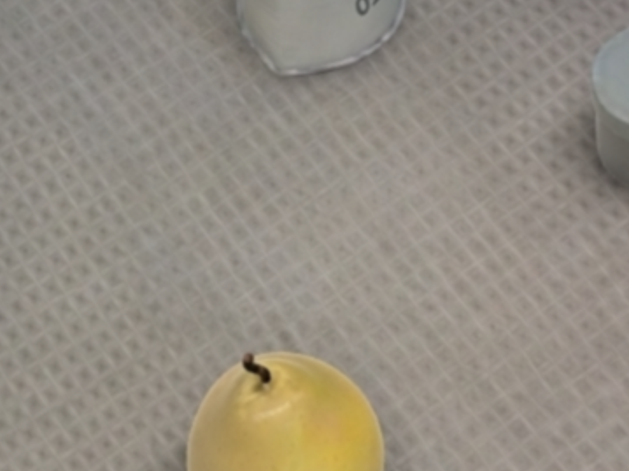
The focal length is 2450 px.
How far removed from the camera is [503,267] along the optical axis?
100.7 centimetres

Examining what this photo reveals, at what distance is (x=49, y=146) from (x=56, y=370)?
111 mm

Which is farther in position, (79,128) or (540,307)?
(79,128)

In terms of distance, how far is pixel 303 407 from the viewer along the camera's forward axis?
0.894 meters

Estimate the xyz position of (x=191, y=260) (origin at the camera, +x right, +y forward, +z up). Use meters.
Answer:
(-0.052, 1.027, -0.010)

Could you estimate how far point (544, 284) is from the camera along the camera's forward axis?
1.001m

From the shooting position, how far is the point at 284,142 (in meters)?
1.051

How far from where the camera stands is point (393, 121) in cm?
105.0

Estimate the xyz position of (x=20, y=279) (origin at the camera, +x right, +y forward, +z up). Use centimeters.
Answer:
(-12.4, 103.3, -1.9)

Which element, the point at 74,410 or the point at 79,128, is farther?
the point at 79,128

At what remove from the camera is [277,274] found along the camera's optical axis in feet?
3.342

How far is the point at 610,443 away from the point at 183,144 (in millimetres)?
232

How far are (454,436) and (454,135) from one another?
0.467 feet

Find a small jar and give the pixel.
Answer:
[617, 153]

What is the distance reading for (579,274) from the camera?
1001 millimetres

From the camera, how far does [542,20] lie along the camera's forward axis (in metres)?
1.067

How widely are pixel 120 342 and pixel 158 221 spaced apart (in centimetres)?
5.9
